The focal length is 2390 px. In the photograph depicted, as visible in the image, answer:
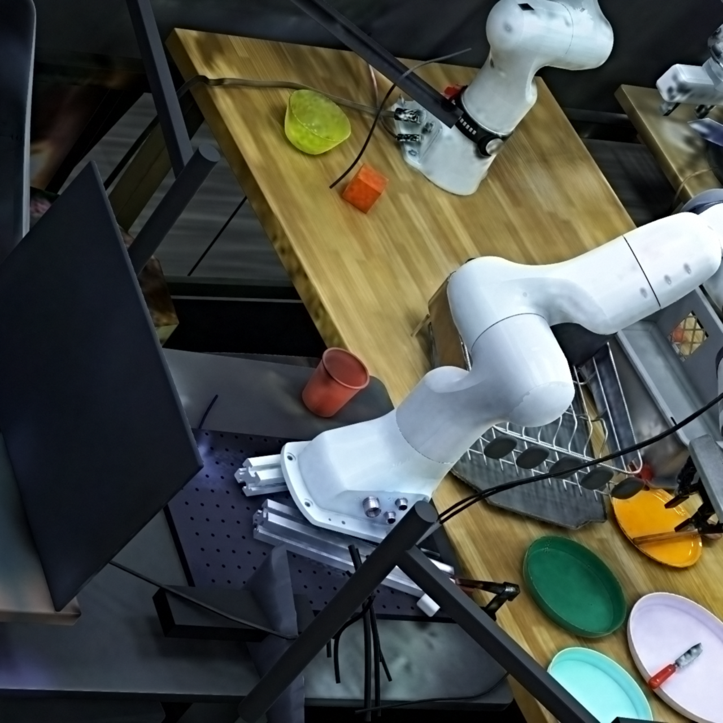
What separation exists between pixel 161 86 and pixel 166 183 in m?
1.847

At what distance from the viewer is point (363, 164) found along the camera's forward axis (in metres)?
4.034

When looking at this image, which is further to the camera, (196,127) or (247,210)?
(247,210)

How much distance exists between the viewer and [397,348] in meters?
3.826

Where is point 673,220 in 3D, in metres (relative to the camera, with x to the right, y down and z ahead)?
(0.406, -0.184, 3.104)

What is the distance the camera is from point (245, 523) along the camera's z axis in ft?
10.659

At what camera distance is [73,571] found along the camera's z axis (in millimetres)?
2801

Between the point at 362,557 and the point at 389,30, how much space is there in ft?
5.140

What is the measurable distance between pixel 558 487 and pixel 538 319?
71.0 centimetres

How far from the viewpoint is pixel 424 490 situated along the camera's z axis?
324.9cm

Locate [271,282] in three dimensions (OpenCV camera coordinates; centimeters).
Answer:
(-18.0, -15.8, 479.1)

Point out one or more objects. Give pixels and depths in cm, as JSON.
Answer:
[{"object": "yellow green bowl", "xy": [304, 127], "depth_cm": 400.3}, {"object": "green plate", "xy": [580, 601], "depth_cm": 363.8}, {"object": "red cup", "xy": [333, 379], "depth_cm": 346.1}, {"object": "knife", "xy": [659, 676], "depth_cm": 356.5}]

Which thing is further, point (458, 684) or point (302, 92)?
point (302, 92)

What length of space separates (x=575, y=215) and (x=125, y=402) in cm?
178.0

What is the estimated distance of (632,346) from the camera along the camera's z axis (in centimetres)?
420.7

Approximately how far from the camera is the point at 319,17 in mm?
3543

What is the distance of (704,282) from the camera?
317.7 cm

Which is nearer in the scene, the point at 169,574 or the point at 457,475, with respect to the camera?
the point at 169,574
